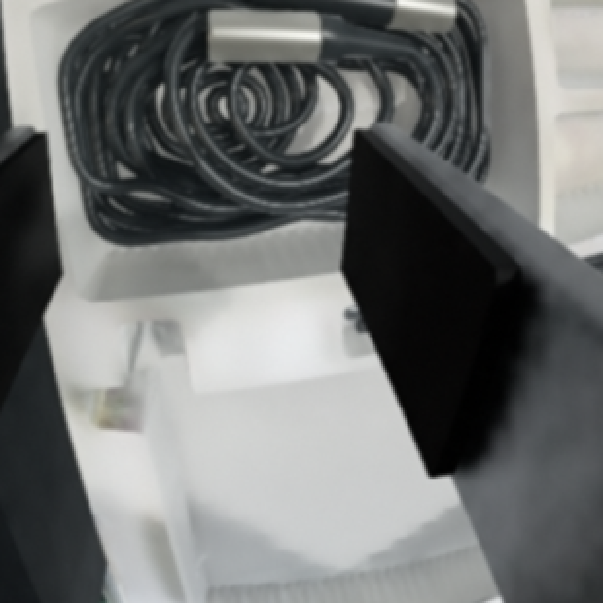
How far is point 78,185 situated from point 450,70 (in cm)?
15.5

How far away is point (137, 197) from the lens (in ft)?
0.68

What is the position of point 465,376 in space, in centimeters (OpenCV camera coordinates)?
(1.7, 0.8, 5.2)

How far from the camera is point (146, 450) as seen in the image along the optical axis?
209 mm

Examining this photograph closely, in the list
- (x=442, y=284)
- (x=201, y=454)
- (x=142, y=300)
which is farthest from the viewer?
(x=201, y=454)

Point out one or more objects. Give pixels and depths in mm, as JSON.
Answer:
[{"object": "coiled black cable", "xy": [372, 41], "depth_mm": 166}]

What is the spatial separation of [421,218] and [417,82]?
0.17 metres

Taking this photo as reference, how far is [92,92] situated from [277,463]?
20.7 cm

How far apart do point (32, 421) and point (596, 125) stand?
0.28 meters

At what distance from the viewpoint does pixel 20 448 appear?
0.09m

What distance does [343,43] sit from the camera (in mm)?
161

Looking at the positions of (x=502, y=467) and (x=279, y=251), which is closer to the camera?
(x=502, y=467)

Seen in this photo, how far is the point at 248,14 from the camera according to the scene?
0.15 m

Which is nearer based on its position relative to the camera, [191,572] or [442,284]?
[442,284]

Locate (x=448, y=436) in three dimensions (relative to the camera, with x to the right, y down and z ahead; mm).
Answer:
(16, 15, 56)

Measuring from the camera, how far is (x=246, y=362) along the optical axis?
0.20 m

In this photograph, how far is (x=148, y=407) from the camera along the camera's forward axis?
0.728 ft

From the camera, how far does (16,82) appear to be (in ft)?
0.48
